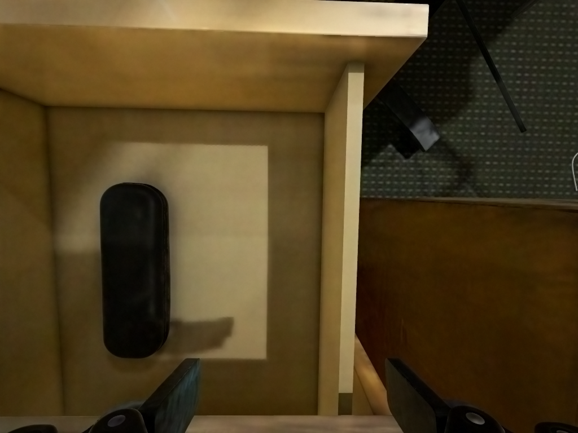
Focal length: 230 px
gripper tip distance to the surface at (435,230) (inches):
8.7
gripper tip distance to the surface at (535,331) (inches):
6.5
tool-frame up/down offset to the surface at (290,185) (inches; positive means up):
5.2
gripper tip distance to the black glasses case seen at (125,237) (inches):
7.8
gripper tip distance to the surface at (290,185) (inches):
7.1
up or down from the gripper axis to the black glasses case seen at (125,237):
up
